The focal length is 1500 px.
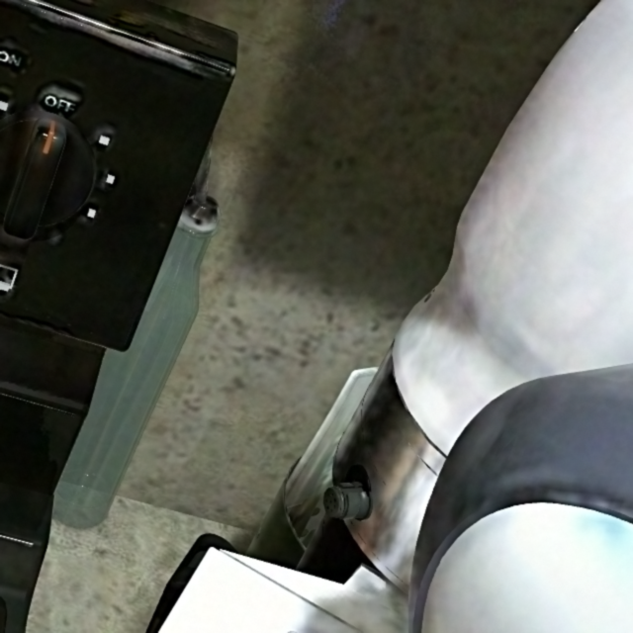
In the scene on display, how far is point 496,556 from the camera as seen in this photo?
10.23 inches

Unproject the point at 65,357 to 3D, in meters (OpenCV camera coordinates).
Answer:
(-0.129, 0.021, 0.772)

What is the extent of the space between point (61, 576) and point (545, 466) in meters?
0.63

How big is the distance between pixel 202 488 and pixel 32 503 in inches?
6.09

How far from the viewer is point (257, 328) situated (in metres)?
0.86

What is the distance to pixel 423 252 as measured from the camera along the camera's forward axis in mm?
837

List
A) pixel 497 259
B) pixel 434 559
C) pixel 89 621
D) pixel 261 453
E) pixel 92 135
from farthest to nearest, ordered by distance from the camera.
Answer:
pixel 261 453 > pixel 89 621 > pixel 92 135 > pixel 497 259 > pixel 434 559

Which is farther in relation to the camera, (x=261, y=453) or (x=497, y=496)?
(x=261, y=453)

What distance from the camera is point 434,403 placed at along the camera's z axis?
0.38 metres

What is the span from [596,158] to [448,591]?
0.11m

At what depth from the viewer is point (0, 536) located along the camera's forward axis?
768mm

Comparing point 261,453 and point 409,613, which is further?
point 261,453

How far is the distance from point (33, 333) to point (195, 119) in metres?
0.17

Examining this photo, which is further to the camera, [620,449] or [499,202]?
[499,202]

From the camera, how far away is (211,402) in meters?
0.89

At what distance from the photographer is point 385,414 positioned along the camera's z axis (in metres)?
0.40

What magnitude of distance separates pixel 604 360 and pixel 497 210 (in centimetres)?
4.4

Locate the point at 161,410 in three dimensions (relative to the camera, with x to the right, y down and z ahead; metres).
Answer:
(-0.092, 0.056, 0.888)

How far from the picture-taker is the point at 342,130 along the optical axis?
79.1cm

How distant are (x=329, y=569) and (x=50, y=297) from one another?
0.951 feet

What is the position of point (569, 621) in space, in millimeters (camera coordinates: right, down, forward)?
(42, 51, 249)

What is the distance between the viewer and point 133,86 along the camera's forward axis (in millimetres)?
655

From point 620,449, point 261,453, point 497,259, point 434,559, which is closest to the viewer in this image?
point 620,449
